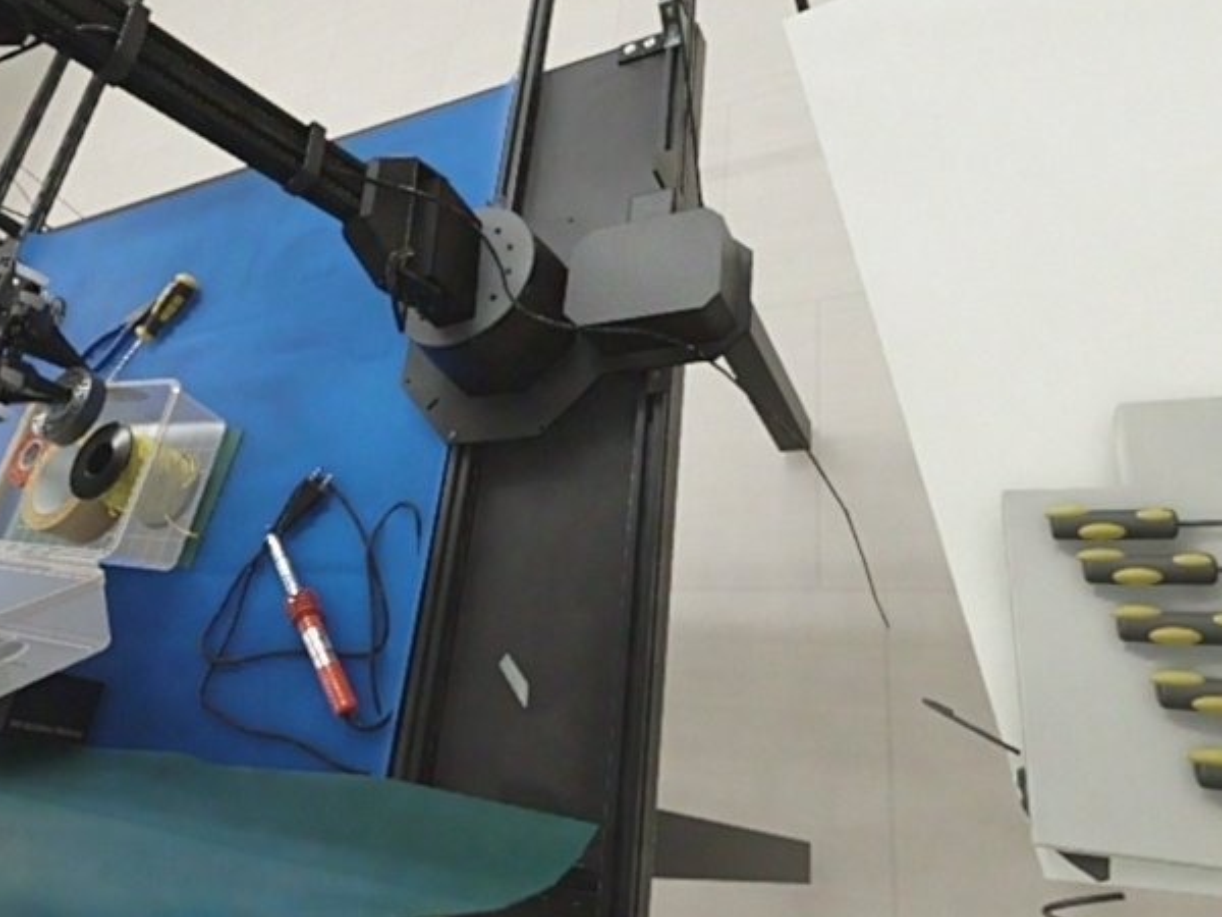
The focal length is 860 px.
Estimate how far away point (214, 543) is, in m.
0.809
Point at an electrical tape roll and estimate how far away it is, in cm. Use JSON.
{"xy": [74, 422], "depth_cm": 78.3}
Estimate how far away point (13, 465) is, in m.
0.961
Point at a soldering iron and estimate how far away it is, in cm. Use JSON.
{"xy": [298, 604], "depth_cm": 69.2}
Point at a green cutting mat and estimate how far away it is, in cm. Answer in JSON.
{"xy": [229, 437], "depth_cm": 86.1}
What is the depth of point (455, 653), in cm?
63.3
